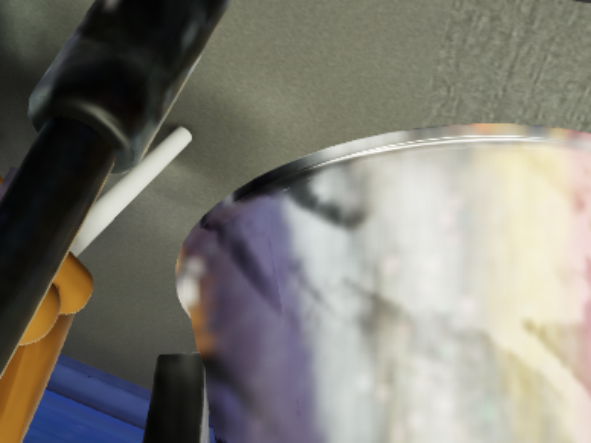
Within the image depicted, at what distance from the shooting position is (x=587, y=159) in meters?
0.139

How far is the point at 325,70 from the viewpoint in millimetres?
1452

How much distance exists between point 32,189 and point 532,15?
1.089 meters

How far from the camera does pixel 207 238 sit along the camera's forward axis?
15.2 cm

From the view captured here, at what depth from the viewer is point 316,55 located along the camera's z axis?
4.708 feet

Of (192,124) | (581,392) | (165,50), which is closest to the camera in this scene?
(581,392)

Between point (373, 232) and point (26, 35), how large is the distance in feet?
5.210

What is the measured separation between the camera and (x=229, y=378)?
0.145 m

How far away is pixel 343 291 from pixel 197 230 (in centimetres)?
2.8

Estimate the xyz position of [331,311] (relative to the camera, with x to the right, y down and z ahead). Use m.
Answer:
(0.004, 0.011, 0.133)

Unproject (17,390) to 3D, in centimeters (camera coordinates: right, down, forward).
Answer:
(-36.9, 22.4, 141.9)

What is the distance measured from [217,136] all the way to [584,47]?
2.007ft

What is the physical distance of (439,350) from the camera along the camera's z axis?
12.7 cm

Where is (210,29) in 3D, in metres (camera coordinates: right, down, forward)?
(-0.021, -0.049, 0.272)

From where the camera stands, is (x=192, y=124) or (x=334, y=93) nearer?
(x=334, y=93)

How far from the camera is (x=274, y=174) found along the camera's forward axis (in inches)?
5.55

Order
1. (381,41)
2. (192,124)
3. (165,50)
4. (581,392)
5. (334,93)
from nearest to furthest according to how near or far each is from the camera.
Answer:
1. (581,392)
2. (165,50)
3. (381,41)
4. (334,93)
5. (192,124)

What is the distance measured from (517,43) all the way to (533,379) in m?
1.211

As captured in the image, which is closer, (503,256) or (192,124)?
(503,256)

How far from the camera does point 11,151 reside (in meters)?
1.930

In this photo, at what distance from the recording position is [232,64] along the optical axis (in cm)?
151.3

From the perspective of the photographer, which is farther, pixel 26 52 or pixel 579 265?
pixel 26 52
